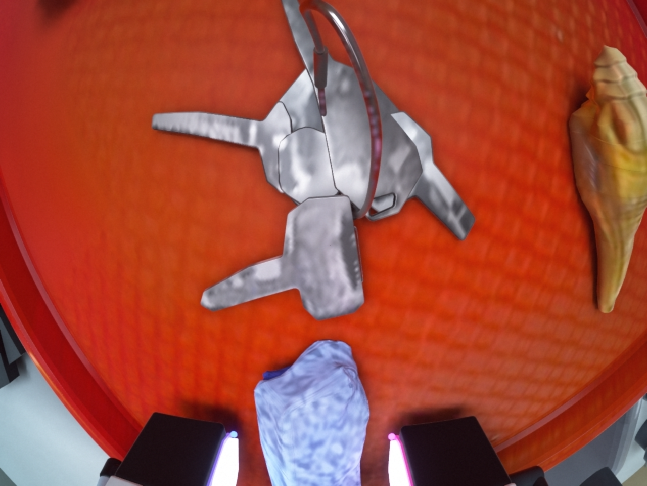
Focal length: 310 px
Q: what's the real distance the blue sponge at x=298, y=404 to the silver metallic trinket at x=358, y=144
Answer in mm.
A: 63
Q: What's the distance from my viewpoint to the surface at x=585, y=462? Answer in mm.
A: 152
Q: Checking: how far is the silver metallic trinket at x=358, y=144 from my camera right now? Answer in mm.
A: 69
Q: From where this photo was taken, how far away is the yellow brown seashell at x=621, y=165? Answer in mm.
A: 49
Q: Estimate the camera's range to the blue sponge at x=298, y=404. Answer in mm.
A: 66
